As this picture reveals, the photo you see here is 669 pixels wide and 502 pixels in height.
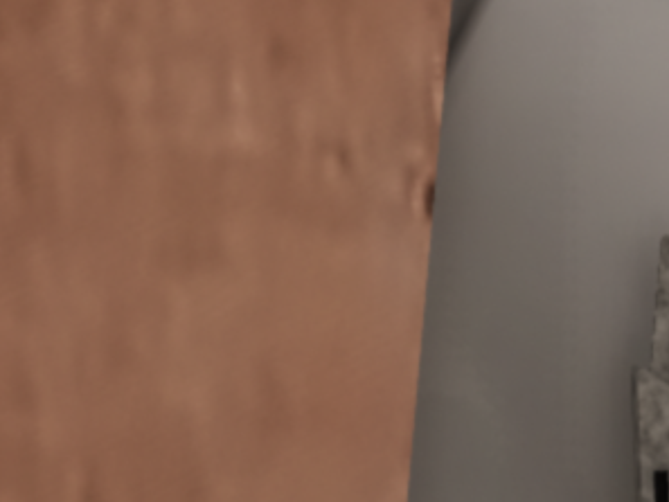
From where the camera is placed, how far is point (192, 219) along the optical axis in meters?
0.23

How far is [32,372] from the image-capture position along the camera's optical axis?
23.0 centimetres

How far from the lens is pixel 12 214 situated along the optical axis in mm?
229

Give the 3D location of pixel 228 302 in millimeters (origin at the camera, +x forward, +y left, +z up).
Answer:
(231, 18, -9)

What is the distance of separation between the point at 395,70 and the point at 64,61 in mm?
56

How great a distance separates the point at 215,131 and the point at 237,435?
5.1 cm

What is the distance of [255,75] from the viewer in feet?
0.75

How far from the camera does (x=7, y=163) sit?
22.9cm

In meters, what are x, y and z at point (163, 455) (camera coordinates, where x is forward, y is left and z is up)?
(0.232, 0.029, -0.034)

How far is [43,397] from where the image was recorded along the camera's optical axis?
0.23 meters

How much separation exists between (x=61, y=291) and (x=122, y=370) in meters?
0.02

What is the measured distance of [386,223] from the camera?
0.760ft

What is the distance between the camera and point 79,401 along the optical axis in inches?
9.08

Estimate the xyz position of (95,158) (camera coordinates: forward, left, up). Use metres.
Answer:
(0.229, 0.040, 0.016)

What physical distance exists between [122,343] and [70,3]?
0.06 meters

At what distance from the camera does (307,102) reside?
0.756ft

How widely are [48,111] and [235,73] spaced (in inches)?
1.27
